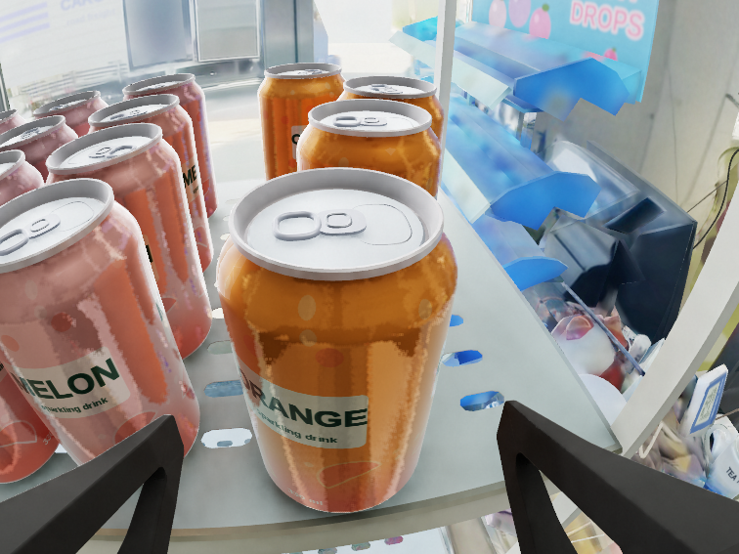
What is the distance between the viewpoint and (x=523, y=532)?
0.092 m

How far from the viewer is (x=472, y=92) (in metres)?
0.407

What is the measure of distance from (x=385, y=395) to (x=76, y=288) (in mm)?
85

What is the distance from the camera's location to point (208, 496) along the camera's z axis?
0.503ft

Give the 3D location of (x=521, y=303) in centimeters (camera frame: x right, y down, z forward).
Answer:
(9.3, 1.6, 25.9)

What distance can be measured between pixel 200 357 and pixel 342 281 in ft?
0.511

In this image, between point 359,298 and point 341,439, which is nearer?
point 359,298

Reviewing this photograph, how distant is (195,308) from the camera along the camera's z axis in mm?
201

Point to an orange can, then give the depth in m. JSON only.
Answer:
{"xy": [326, 311], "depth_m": 0.090}

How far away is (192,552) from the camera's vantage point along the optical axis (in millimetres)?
145

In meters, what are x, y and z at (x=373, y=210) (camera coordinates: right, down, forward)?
(0.001, -0.018, 0.118)

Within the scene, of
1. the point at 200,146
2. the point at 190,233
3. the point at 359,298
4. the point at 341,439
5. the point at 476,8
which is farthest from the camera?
the point at 476,8

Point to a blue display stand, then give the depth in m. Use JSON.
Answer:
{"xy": [528, 39], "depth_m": 0.552}

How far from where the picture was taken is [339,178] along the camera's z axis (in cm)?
13.0

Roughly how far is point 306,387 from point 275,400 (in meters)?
0.014

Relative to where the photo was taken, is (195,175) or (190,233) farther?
(195,175)

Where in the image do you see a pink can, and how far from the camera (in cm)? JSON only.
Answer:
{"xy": [99, 323], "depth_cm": 10.6}

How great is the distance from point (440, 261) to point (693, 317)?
4.35 inches

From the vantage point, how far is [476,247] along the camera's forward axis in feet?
1.011

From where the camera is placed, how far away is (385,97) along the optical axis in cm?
21.4
